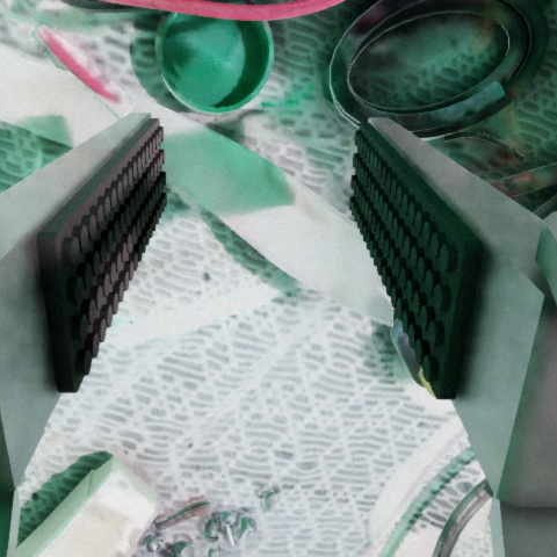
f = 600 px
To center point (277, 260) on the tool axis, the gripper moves 0.5 cm right and 3.0 cm down.
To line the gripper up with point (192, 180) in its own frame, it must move 1.2 cm down.
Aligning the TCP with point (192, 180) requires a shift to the left.
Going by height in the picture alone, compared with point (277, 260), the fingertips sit higher.
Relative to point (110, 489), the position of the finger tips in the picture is higher.
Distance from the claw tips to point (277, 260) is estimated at 3.5 cm.
